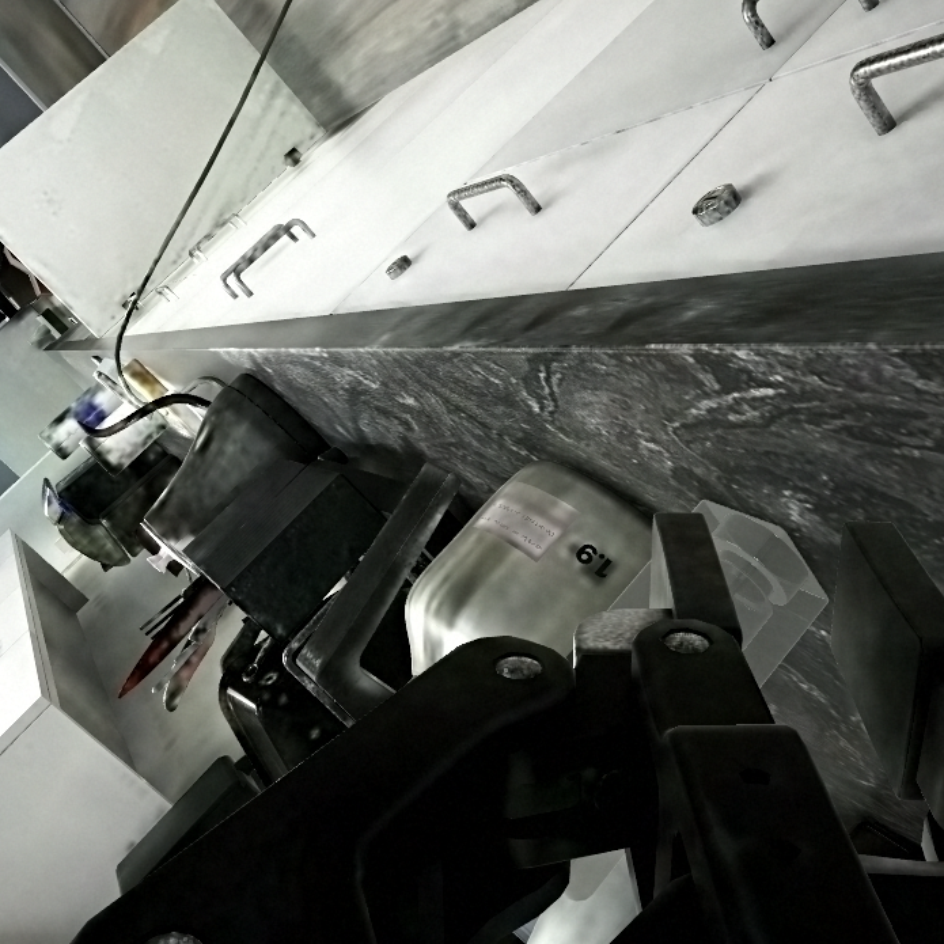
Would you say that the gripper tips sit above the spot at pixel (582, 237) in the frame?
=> No.
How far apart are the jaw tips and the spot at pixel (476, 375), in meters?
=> It's 0.407 meters.
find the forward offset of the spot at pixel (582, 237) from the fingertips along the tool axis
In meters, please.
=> The spot at pixel (582, 237): 0.443 meters.
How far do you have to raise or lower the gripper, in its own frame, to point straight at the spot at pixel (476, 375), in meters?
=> You'd move 0.085 meters down.
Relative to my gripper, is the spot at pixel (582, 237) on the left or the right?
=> Left!
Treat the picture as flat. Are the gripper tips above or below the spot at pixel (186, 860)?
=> In the picture, the gripper tips are above the spot at pixel (186, 860).
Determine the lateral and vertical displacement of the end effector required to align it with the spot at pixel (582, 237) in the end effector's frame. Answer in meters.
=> Move 0.019 meters left and 0.024 meters down.
